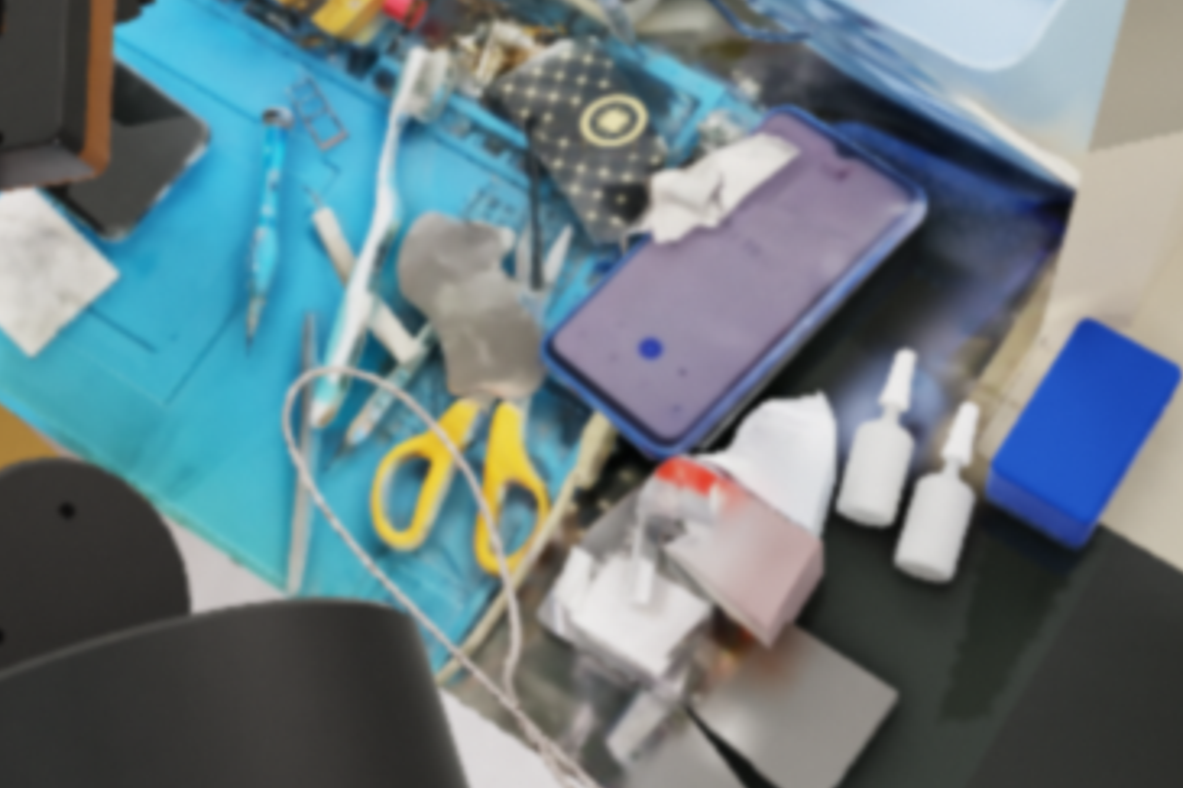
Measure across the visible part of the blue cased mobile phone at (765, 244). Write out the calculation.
Actual size ≈ 16.2 cm
Edge pixels: (599, 411), (861, 149)
Size in the image = √((861 - 599)² + (411 - 149)²) = 371 px
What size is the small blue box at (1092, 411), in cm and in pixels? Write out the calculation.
Actual size ≈ 8.6 cm
Edge pixels: (1027, 521), (1135, 340)
Size in the image = √((1135 - 1027)² + (521 - 340)²) = 211 px
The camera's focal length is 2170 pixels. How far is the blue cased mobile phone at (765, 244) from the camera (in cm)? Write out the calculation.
Depth = focal length · actual size / size in the image = 2170 · 16.2 / 371 = 94.8 cm
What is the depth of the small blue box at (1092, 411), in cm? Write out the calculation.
Depth = focal length · actual size / size in the image = 2170 · 8.6 / 211 = 88.4 cm
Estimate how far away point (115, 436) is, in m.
0.98
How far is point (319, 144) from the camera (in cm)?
101.5
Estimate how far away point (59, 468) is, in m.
0.59
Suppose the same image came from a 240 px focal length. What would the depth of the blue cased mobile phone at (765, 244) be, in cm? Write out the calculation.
Depth = focal length · actual size / size in the image = 240 · 16.2 / 371 = 10.5 cm
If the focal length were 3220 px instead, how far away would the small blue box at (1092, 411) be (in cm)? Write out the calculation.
Depth = focal length · actual size / size in the image = 3220 · 8.6 / 211 = 131.2 cm
